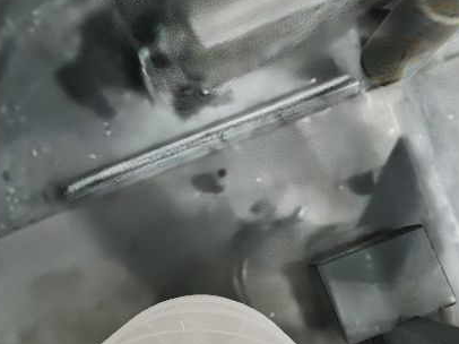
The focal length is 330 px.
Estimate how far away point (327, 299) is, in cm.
18.9
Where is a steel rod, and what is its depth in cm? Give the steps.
Location: (226, 135)
Endpoints: (63, 193), (358, 82)
Size in the image = √((358 - 63)² + (193 - 82)²) = 315 px
True size ≈ 19.5 cm
Distance from the camera = focal length · true size / size in the image = 330 · 19.5 / 315 = 20.4 cm
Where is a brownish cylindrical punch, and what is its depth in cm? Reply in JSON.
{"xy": [435, 8], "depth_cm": 16.1}
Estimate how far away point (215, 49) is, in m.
0.190
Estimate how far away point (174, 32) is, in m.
0.197
